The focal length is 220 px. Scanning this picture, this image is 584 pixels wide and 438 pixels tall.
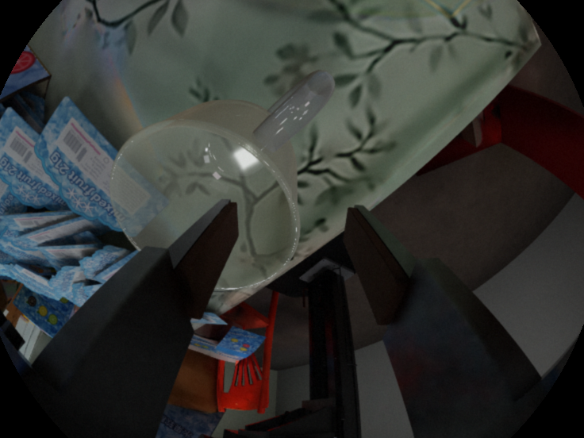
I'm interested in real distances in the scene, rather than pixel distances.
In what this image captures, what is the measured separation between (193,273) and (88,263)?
272 millimetres

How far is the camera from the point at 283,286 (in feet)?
3.303

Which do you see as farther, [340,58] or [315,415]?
[315,415]

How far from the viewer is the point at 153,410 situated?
22 mm

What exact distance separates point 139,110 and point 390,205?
115.8 centimetres

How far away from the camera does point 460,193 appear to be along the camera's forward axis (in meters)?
1.009

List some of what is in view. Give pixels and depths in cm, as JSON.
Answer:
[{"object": "blue white cardboard", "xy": [229, 345], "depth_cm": 76.8}, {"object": "blue packet", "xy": [75, 177], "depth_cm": 12.1}, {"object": "orange plastic seat", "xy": [233, 398], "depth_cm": 78.1}]

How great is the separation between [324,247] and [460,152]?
1.921 feet

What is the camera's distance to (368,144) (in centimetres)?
15.1

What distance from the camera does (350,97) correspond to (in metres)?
0.130

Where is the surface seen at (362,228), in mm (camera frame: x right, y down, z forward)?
(22, 3, 65)

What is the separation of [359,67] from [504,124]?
1.872 feet

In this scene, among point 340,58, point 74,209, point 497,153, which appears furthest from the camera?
point 497,153

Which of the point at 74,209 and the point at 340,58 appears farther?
the point at 74,209

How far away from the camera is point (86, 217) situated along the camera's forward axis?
5.67 inches

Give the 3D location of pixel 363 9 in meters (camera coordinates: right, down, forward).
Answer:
(0.048, -0.137, 0.088)

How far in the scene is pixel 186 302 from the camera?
4.3 centimetres

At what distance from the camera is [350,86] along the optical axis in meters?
0.125
